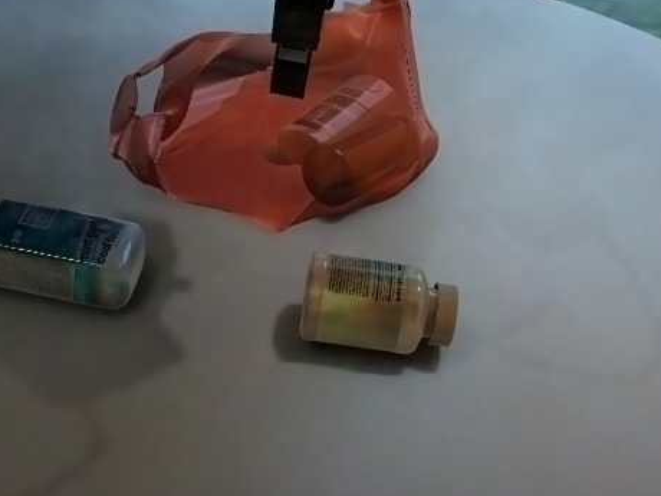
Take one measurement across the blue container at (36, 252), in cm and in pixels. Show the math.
Real size ≈ 5.8 cm
Opposite edges: (50, 297), (68, 210)
Size in the image = sqrt((68 - 50)^2 + (297 - 210)^2) = 89 px
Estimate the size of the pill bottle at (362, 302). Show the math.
Real size ≈ 8.3 cm
Opposite edges: (304, 294), (436, 313)
Size in the image = sqrt((436 - 304)^2 + (313 - 294)^2) = 133 px
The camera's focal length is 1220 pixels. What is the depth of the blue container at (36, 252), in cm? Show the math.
Distance = focal length * real size / size in the image = 1220 * 5.8 / 89 = 79.5 cm
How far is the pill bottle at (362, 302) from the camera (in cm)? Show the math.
Distance = focal length * real size / size in the image = 1220 * 8.3 / 133 = 76.1 cm
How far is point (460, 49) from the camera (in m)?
1.16
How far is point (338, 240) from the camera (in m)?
0.87
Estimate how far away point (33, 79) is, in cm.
97.5
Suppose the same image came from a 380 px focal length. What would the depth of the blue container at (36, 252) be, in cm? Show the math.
Distance = focal length * real size / size in the image = 380 * 5.8 / 89 = 24.8 cm
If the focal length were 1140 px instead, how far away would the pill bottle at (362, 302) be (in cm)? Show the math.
Distance = focal length * real size / size in the image = 1140 * 8.3 / 133 = 71.1 cm
